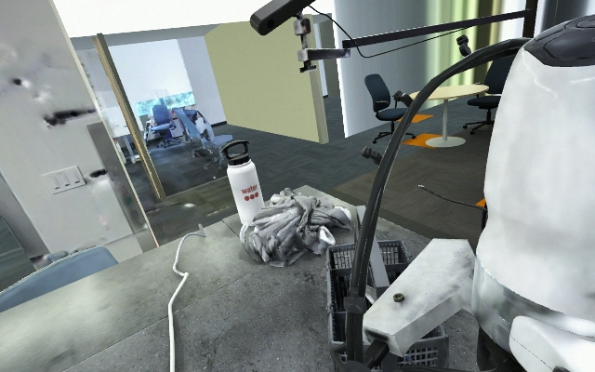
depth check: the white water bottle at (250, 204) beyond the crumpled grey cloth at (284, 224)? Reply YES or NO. YES
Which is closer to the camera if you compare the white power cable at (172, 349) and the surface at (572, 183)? Going with the surface at (572, 183).
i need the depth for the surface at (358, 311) 126 mm or so.
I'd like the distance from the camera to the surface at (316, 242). 752 mm.
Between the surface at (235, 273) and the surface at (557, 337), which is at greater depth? I'd go with the surface at (235, 273).
